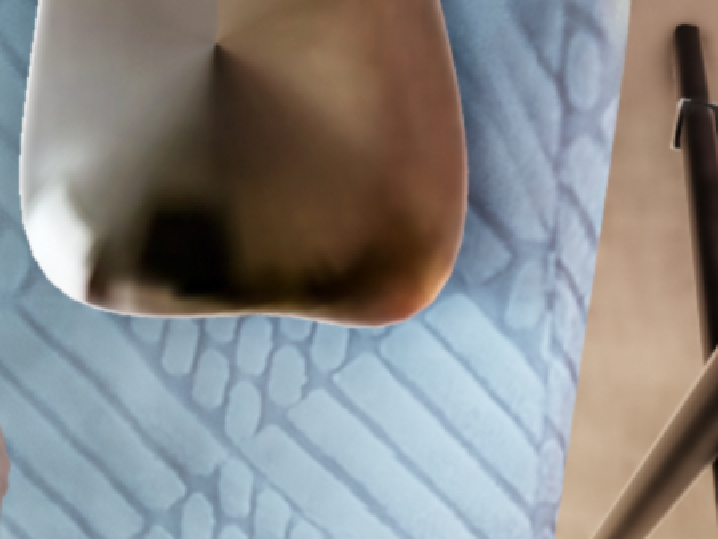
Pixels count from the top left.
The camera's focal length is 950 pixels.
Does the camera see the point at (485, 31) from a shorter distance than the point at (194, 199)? No
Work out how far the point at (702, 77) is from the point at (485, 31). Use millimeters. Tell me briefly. Roughly 414 mm in a straight line.
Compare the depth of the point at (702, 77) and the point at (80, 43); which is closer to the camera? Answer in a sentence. The point at (80, 43) sits closer.
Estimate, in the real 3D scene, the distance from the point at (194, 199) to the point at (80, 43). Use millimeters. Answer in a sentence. It's about 35 mm.
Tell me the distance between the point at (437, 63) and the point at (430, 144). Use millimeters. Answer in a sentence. They're about 16 mm apart.
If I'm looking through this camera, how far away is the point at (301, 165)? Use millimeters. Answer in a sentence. It's about 168 mm away.
